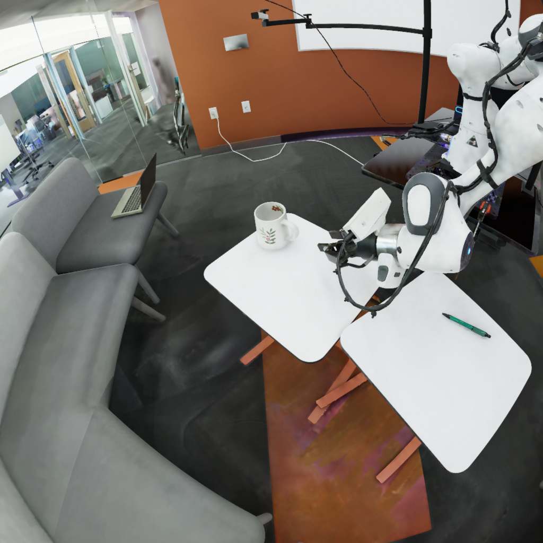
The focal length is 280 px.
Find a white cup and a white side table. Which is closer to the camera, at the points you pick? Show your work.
White cup: at (270, 225), depth ≈ 74.0 cm
White side table: at (476, 391), depth ≈ 45.7 cm
Depths: 45.7 < 74.0
Closer: white side table
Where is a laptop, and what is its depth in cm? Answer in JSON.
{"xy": [130, 203], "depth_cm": 142.1}
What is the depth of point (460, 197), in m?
0.429
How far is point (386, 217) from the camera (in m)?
1.752
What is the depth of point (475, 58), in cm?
41.1
